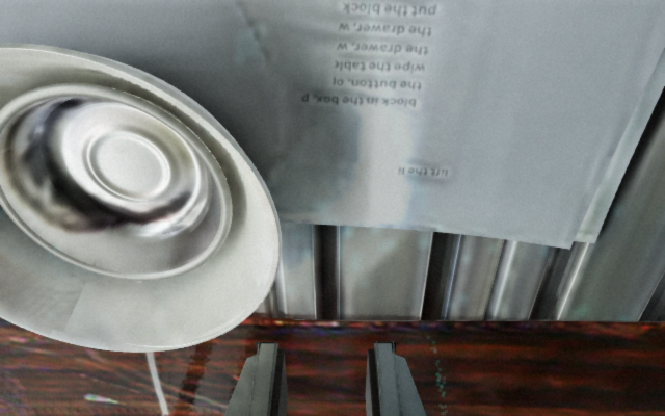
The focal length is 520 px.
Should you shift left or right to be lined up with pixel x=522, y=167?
From what I can see, right.

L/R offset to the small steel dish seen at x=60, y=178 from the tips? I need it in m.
Estimate: 0.079 meters to the left.

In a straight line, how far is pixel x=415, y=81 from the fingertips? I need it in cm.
Approximately 7.7 centimeters.

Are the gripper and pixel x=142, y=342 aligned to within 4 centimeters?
Nope.

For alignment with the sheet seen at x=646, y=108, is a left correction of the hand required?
Nope.

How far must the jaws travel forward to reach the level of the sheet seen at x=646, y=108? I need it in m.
0.044 meters more.

